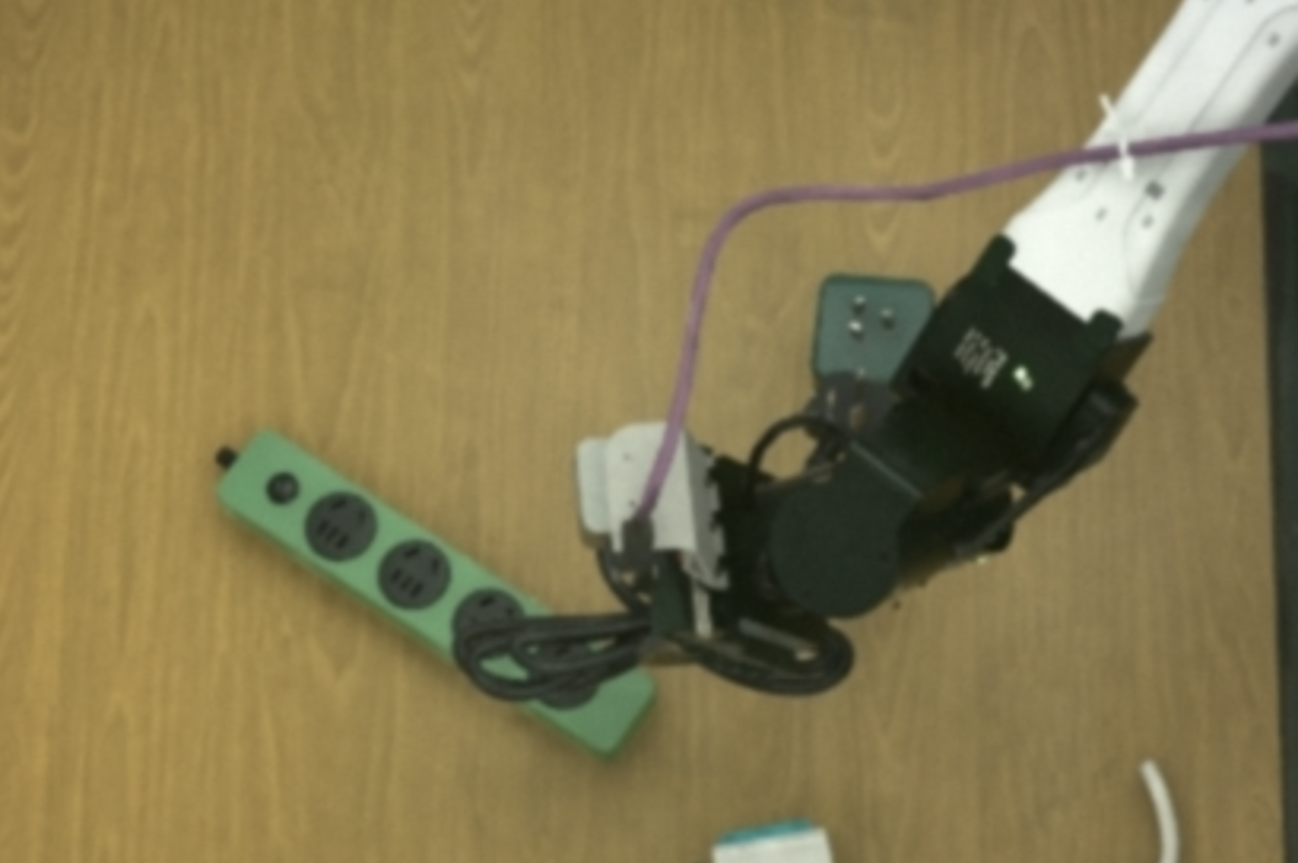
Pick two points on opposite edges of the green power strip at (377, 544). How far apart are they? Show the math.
Real size: about 4.9 cm
Endpoints: (346, 594), (399, 512)
Size in the image = sqrt((399 - 346)^2 + (594 - 512)^2) = 98 px
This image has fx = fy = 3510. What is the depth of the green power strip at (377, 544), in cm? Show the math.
Depth = focal length * real size / size in the image = 3510 * 4.9 / 98 = 175.5 cm
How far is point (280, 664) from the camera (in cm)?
174.5
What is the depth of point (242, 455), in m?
1.754
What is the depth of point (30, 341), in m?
1.820
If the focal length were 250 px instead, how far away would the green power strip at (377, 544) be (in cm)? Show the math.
Depth = focal length * real size / size in the image = 250 * 4.9 / 98 = 12.5 cm
